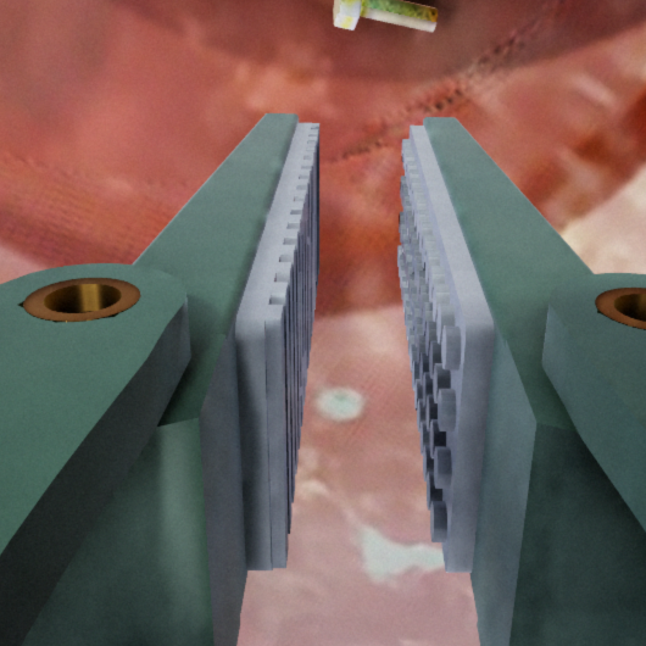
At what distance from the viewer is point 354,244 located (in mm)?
163

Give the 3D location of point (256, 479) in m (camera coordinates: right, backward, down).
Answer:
(-0.005, -0.062, 0.011)

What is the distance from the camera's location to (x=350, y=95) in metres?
0.15

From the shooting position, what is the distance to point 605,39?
5.83 inches

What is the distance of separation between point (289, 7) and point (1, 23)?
0.05m

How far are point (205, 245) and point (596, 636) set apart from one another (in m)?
0.04

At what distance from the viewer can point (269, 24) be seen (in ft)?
0.49

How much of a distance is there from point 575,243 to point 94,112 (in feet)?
0.31

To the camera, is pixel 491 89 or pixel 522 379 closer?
pixel 522 379

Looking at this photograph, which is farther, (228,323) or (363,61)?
(363,61)

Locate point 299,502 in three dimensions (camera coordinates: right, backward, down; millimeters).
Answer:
(-5, -182, 39)

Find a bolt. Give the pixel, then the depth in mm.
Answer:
(345,10), 141 mm

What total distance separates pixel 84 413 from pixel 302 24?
0.420ft

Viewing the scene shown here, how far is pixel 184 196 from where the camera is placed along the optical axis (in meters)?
0.16

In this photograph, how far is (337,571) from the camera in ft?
0.62

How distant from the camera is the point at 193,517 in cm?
4.6

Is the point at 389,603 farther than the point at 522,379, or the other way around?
the point at 389,603

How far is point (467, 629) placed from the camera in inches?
7.55
